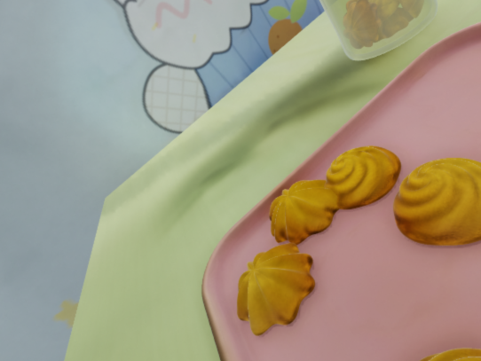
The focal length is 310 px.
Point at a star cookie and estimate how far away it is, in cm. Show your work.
Location: (279, 284)
Opposite edges: (250, 324), (298, 247)
Span in the image = √((298 - 250)² + (324 - 247)²) = 91 px
Physical span ≈ 4.2 cm
Distance from the camera = focal length × physical span / span in the image = 310 × 4.2 / 91 = 14.3 cm
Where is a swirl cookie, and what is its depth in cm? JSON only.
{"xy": [465, 189], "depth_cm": 10.9}
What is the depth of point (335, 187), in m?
0.16
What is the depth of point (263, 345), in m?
0.13
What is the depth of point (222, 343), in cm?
12.8
